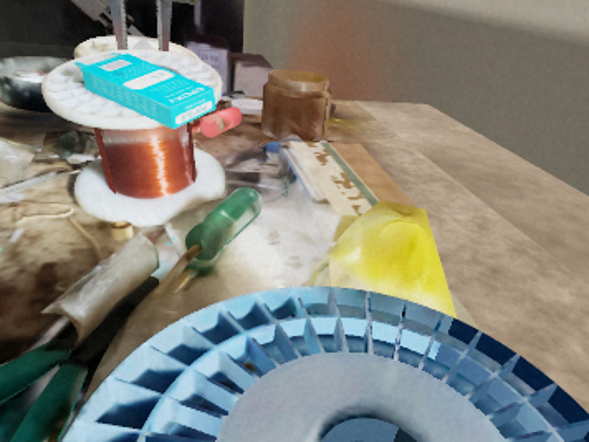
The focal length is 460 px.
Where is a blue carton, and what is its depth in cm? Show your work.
Pixel: (138, 78)
Endpoints: (78, 61), (206, 114)
Span in the image = √((206 - 78)² + (114 - 61)²) = 139 px
True span ≈ 10.3 cm
Depth = focal length · true span / span in the image = 460 · 10.3 / 139 = 34.1 cm
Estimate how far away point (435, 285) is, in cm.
23.1
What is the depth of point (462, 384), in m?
0.137
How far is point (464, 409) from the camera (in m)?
0.119
